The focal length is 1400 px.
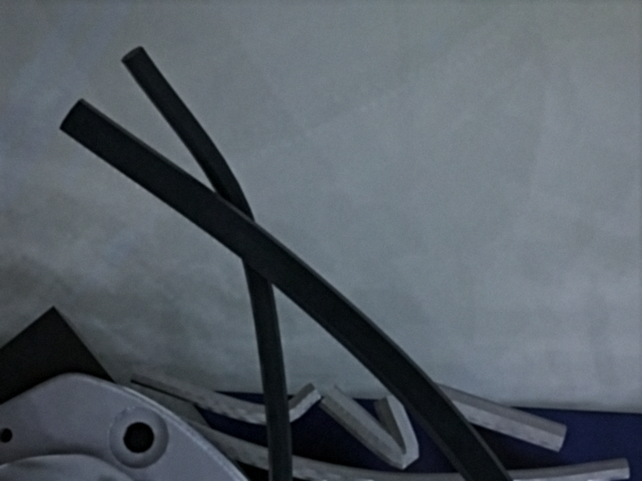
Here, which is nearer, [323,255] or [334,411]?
[334,411]

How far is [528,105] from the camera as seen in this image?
0.468m

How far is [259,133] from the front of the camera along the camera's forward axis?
467 mm

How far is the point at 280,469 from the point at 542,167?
163 mm

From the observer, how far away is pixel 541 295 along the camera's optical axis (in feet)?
1.494

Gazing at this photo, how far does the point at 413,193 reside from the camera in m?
0.463

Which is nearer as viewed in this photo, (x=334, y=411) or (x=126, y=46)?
(x=334, y=411)

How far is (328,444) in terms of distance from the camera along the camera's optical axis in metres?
0.442

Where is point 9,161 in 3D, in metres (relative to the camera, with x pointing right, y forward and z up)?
(-0.103, 0.465, 0.026)

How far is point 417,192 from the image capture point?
46.3 cm

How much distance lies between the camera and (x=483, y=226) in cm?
46.0

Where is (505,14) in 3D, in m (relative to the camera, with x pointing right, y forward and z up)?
(0.063, 0.475, 0.077)

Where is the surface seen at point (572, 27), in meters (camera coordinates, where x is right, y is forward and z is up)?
(0.085, 0.474, 0.072)

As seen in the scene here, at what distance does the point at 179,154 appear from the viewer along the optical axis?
1.527 feet

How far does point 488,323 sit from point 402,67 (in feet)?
0.298

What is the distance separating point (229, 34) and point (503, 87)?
94mm

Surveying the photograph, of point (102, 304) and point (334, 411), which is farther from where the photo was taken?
point (102, 304)

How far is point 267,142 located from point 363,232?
4.4cm

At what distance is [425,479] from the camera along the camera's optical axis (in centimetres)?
41.2

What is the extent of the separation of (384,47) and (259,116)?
48 millimetres

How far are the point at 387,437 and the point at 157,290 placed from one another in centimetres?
9.4
